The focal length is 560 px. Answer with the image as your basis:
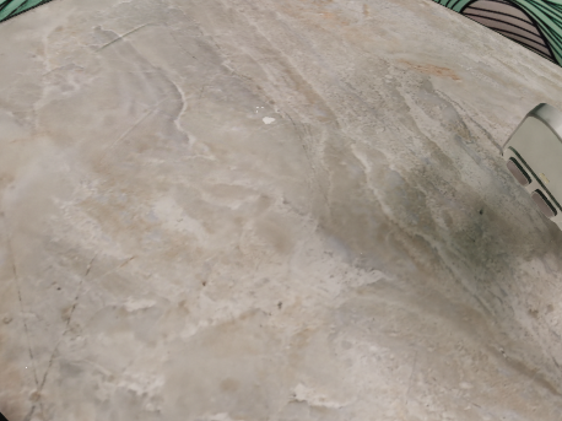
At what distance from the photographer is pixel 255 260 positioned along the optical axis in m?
0.283

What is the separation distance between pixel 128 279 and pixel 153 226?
0.036 metres

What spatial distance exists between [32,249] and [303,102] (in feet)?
0.680

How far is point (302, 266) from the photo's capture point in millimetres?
285

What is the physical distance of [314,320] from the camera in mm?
263

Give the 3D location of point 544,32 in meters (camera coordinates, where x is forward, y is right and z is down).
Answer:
(0.582, 0.299, -0.213)

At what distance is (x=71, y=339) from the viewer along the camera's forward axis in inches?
9.35

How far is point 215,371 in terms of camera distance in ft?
0.778

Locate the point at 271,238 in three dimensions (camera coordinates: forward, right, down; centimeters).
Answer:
(29.5, -0.5, 1.5)

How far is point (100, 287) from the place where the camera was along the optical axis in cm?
25.9

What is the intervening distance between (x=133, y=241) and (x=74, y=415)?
9.7 centimetres

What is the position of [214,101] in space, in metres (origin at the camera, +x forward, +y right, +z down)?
(0.373, -0.046, -0.073)

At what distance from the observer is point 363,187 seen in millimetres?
334

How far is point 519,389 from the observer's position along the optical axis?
0.811 feet

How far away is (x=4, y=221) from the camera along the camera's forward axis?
27.8 cm
